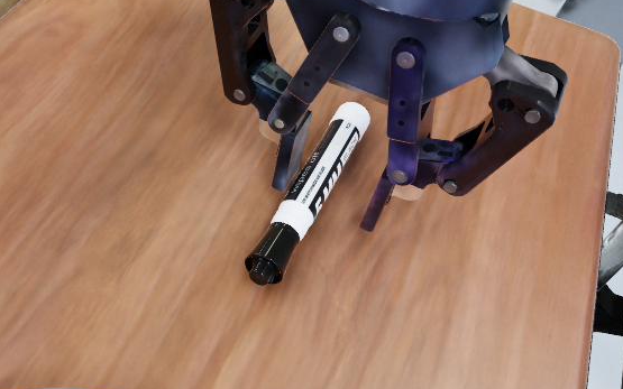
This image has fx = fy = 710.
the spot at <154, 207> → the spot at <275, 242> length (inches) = 2.5
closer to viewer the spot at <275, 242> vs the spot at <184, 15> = spot at <275, 242>
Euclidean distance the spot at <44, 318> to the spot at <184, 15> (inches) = 8.5
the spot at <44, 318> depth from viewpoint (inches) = 11.0
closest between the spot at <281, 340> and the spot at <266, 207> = spot at <281, 340>
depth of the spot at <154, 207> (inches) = 12.9
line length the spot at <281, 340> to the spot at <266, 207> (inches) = 2.8
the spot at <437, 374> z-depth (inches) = 11.8
